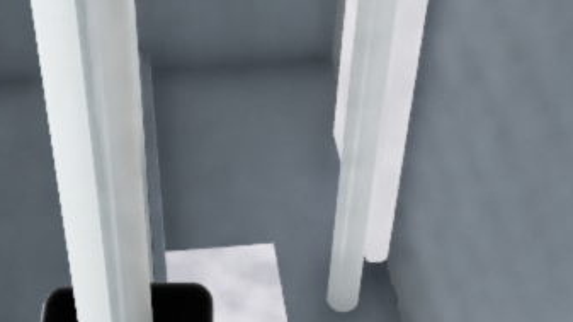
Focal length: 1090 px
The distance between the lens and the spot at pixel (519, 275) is 19.2 centimeters.
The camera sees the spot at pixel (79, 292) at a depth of 8.9 centimeters.
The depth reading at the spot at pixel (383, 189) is 27.4 centimeters.
